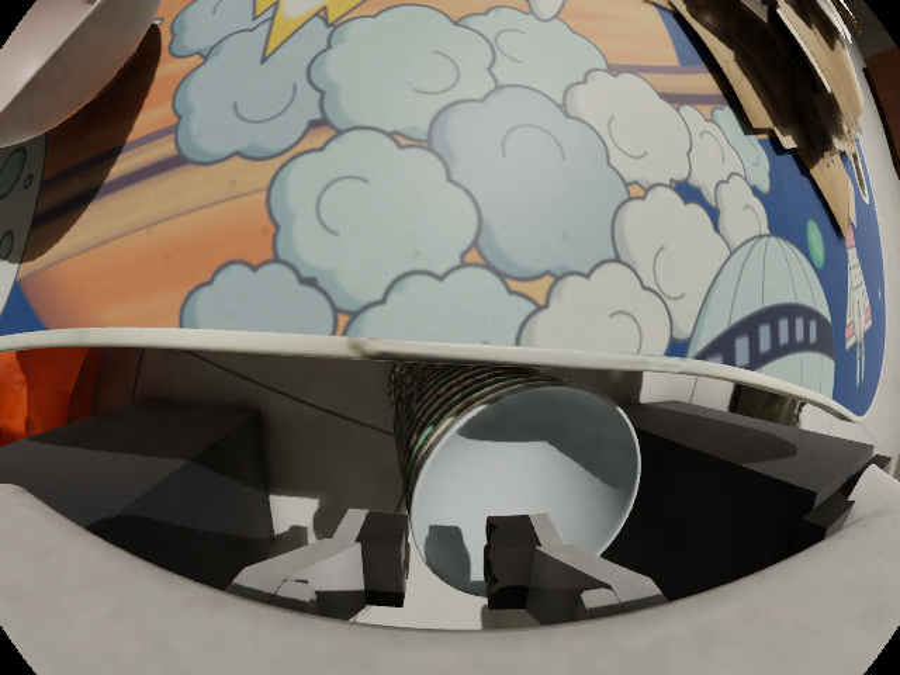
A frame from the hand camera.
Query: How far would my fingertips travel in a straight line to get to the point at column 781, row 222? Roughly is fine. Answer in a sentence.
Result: Distance from the claw tips to the point at column 781, row 222 is estimated at 0.15 m.
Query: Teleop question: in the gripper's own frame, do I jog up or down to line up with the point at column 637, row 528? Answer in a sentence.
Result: For pointing at the point at column 637, row 528, the required vertical shift in the gripper frame is down.
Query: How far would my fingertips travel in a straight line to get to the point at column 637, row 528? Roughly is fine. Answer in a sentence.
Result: Distance from the claw tips to the point at column 637, row 528 is estimated at 0.26 m.
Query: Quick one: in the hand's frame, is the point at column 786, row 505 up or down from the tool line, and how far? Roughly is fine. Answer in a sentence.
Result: In the end effector's frame, the vertical correction needed to align with the point at column 786, row 505 is 0.04 m down.
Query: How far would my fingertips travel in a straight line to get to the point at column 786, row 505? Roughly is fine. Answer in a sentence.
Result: Distance from the claw tips to the point at column 786, row 505 is estimated at 0.20 m.
